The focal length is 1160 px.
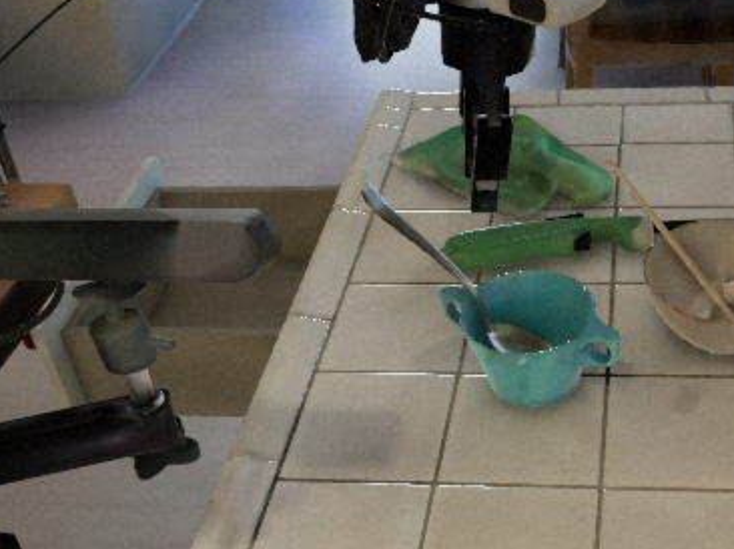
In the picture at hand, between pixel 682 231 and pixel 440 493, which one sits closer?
pixel 440 493

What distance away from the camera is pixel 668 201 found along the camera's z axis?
3.342 feet

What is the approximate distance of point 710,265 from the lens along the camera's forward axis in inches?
35.06

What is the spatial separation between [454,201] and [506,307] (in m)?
0.22

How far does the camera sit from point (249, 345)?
1.11 m

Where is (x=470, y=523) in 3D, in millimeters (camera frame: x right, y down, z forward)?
(68, 163, 757)

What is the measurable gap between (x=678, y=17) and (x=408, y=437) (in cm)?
181.2

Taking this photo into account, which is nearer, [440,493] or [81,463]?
[81,463]

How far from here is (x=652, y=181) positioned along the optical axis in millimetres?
1049

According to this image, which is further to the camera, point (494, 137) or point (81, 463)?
point (494, 137)

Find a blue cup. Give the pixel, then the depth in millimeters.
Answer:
(522,291), 866 millimeters

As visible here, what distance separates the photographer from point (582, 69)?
8.187 feet

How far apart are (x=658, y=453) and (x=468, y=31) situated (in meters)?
0.33

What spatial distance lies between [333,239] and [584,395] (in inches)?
11.97

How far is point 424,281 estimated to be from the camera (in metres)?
0.98

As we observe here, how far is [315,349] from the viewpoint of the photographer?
926 mm

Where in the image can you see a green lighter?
(516, 239)

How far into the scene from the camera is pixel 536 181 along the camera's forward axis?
3.464 feet

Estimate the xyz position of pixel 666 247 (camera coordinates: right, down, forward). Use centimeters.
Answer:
(23.3, -2.1, 88.2)
